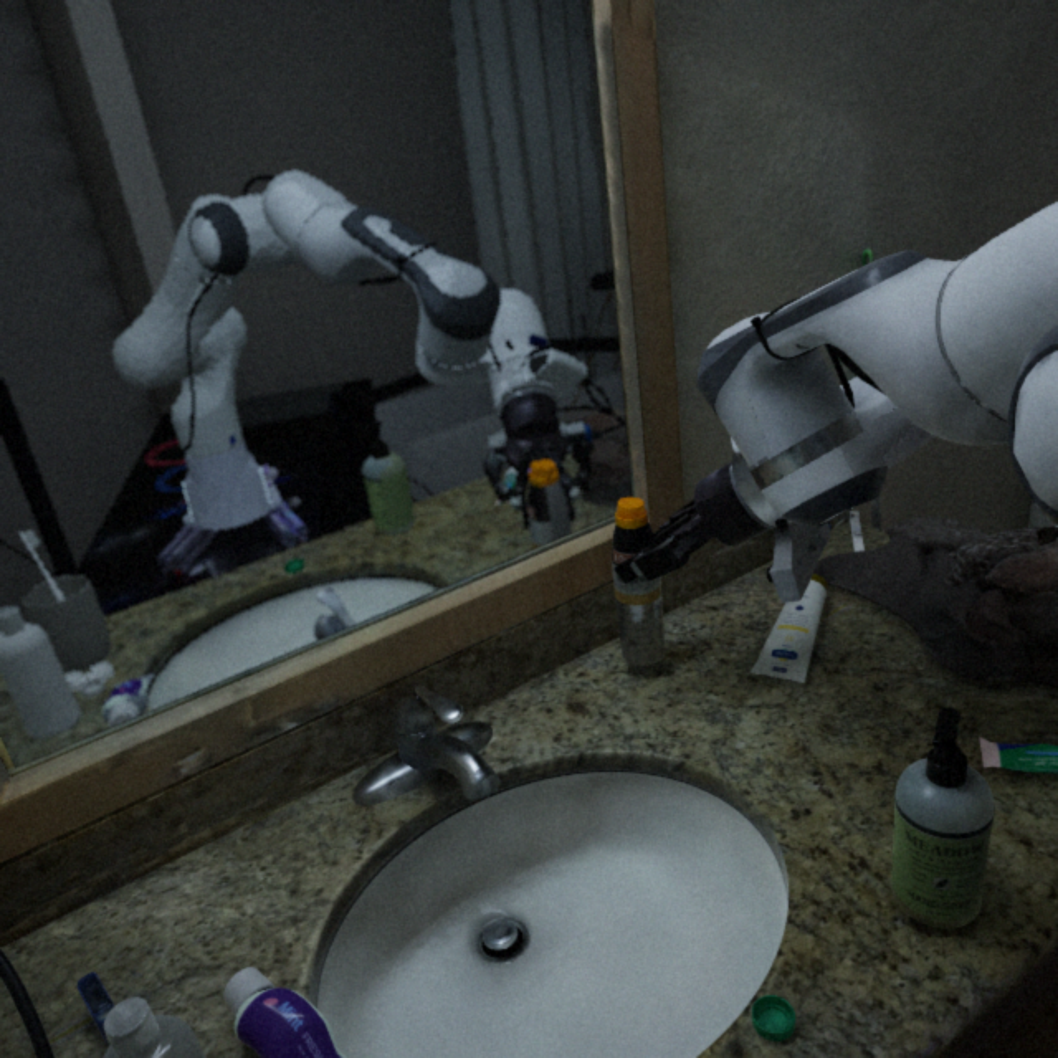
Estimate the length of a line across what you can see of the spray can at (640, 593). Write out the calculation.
Physical size ~ 5.1 cm
Edge pixels: (615, 596), (661, 591)
Size in the image = sqrt((661 - 615)**2 + (596 - 591)**2) = 46 px
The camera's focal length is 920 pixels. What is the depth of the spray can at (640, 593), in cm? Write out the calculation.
Distance from the camera = focal length * physical size / size in the image = 920 * 5.1 / 46 = 102.0 cm
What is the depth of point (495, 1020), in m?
0.863
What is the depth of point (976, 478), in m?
1.528
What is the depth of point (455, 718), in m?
0.833
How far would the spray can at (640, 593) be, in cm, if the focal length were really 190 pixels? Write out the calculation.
Distance from the camera = focal length * physical size / size in the image = 190 * 5.1 / 46 = 21.1 cm
